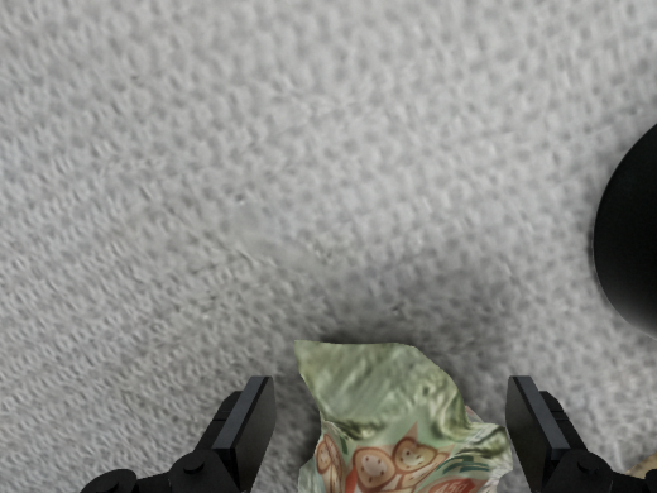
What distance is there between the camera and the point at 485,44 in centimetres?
13.0

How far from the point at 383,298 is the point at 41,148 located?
0.133 meters

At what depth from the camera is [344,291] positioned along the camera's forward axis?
6.36 inches

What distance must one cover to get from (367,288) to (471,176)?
58 mm

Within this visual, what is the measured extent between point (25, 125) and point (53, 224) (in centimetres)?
3.5

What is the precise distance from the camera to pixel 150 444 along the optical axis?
19.5cm

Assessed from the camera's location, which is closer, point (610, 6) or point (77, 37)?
point (610, 6)

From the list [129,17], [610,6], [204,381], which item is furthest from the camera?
[204,381]

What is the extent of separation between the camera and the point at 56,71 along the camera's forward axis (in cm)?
15.5

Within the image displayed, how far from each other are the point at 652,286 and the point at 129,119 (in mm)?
179

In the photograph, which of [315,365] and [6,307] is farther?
[6,307]

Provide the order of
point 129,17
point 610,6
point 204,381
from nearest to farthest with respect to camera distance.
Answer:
1. point 610,6
2. point 129,17
3. point 204,381

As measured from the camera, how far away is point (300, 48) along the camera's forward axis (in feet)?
0.458

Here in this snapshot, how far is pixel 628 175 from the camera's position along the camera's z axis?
0.123m

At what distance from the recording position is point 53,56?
0.153 m

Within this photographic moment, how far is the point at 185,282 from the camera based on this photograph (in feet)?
0.560

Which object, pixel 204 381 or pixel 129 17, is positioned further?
pixel 204 381

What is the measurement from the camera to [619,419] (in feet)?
0.526

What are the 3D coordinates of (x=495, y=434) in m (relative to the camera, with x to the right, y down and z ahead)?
(0.063, 0.070, 0.146)

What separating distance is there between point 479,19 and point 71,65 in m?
0.135

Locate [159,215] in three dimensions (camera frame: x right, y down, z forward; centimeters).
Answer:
(-6.0, -1.1, 16.4)

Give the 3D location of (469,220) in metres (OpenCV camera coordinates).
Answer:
(0.053, -0.009, 0.147)

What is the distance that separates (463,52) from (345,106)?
0.140ft
